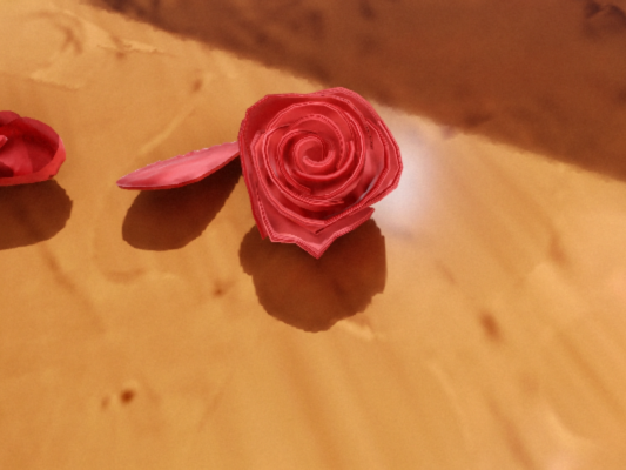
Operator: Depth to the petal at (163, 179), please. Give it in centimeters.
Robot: I'd estimate 10.2 centimetres.
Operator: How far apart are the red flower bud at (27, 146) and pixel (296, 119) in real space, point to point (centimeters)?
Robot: approx 6.9 centimetres
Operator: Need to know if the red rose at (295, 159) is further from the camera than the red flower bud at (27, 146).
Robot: no
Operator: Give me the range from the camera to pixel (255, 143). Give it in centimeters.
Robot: 9.2 centimetres or so.
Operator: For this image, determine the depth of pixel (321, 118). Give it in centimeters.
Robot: Estimated at 8.6 centimetres.
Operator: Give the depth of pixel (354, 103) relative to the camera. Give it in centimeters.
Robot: Estimated at 9.3 centimetres.
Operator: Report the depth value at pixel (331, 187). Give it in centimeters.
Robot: It's about 9.0 centimetres away.
